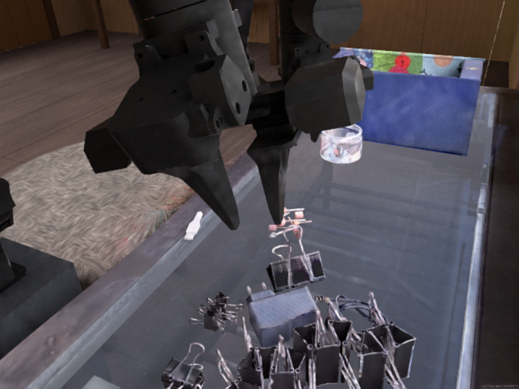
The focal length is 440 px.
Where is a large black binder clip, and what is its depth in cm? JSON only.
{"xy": [293, 266], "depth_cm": 51.0}
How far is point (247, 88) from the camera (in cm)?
22.6
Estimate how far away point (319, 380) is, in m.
0.40
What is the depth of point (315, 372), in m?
0.39
